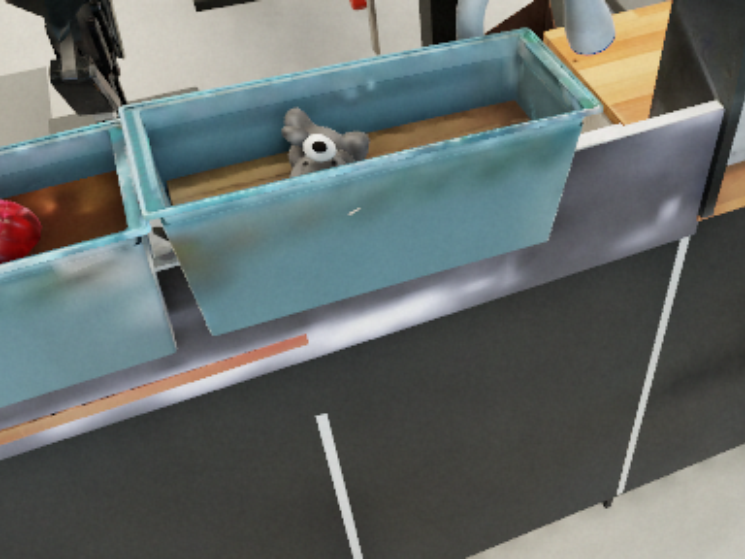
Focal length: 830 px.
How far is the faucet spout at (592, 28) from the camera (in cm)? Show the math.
Physical span ≈ 3.6 cm
Edges: (565, 28), (615, 28)
Span in the image = 615 − 565 = 50 px
Depth = focal length × physical span ÷ span in the image = 830 × 3.6 ÷ 50 = 59.8 cm
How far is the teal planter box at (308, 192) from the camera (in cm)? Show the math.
Physical span ≈ 24.6 cm
Edges: (161, 222), (577, 139)
Span in the image = √((577 − 161)² + (222 − 139)²) = 424 px
Depth = focal length × physical span ÷ span in the image = 830 × 24.6 ÷ 424 = 48.2 cm
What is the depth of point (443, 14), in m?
1.06
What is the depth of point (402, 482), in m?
0.82
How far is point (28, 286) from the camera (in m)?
0.43
